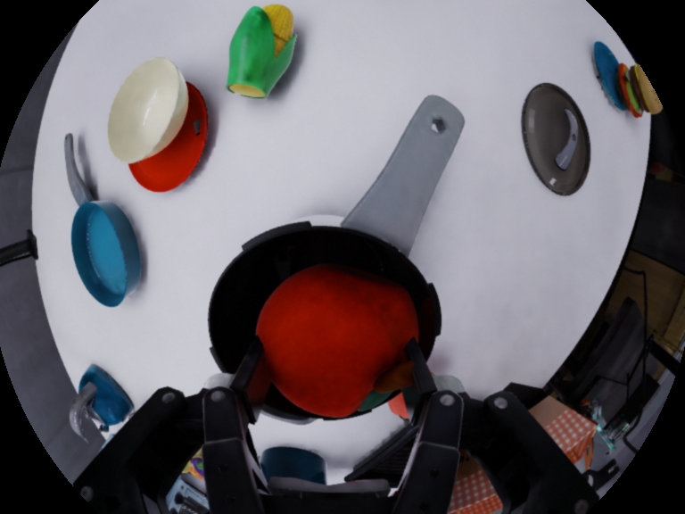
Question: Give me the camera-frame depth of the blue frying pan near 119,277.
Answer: Approx. 18.9 cm.

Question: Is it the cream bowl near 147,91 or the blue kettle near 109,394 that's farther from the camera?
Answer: The blue kettle.

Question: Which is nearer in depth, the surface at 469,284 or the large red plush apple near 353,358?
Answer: The large red plush apple near 353,358.

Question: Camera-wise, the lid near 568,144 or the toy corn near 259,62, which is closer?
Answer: The toy corn.

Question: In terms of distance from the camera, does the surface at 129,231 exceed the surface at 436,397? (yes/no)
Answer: Yes.

